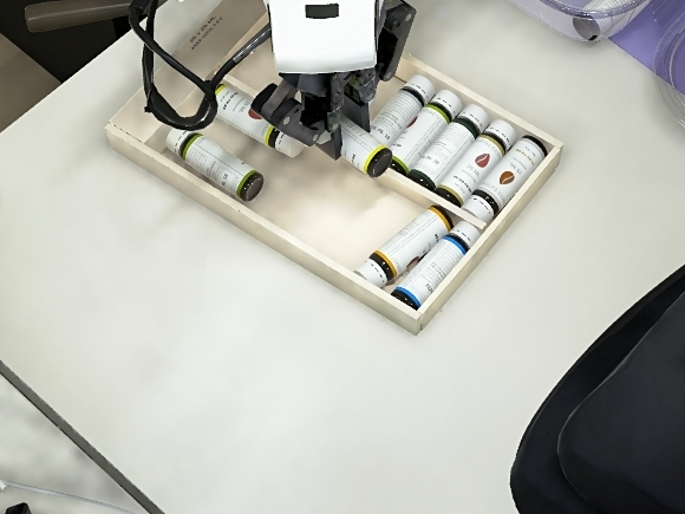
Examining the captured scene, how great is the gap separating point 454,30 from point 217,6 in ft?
0.587

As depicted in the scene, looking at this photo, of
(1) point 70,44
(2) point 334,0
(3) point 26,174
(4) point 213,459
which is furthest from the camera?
(1) point 70,44

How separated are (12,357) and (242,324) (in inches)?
6.44

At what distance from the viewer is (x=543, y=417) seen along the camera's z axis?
128.3 centimetres

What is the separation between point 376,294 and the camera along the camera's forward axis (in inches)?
67.47

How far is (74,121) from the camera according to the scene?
1.841m

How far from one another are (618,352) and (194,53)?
0.628 metres

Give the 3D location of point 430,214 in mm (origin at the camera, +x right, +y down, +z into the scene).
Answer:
(62, -30, 1747)

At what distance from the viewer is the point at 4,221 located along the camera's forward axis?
1796 millimetres

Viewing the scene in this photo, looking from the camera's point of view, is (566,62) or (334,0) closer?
(334,0)

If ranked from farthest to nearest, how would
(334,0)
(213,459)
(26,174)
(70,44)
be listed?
(70,44), (26,174), (213,459), (334,0)

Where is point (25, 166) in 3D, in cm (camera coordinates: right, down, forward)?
(-23.4, -6.7, 182.1)

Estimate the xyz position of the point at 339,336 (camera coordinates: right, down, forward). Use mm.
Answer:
(-2, 55, 1728)

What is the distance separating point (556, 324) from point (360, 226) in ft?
0.528

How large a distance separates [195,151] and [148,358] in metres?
0.163

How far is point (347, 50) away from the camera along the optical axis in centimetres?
151.4

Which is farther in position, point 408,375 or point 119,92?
point 119,92

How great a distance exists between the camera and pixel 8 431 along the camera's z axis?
67.02 inches

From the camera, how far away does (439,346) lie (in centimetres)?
171.9

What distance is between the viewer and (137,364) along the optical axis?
5.660ft

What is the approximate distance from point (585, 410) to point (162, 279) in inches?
23.17

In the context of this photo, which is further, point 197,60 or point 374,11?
point 197,60

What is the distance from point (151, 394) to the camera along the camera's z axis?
5.617ft
